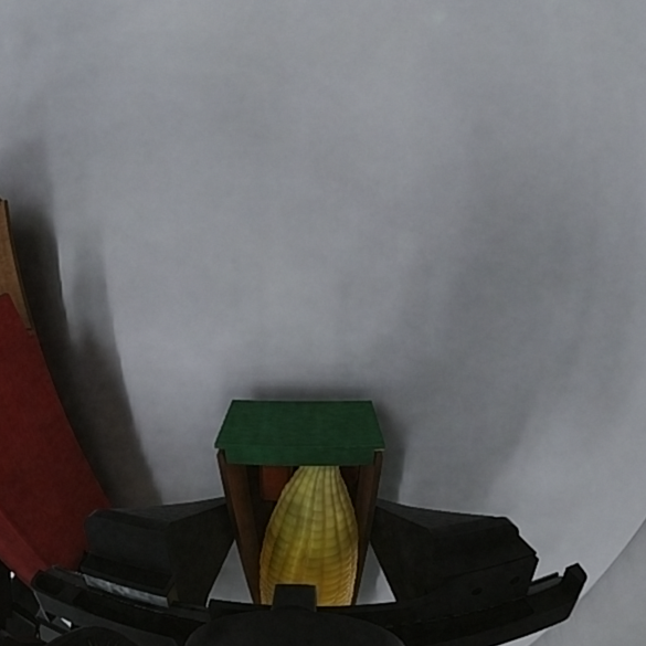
Question: The surface at (251, 330) is how far from the camera?
Answer: approx. 0.145 m

Question: Determine whether the surface at (485, 478) is located at a distance greater than 0.3 m from the camera.
Answer: no

Question: So which is further, the surface at (547, 532) or the surface at (122, 40)?
Answer: the surface at (547, 532)

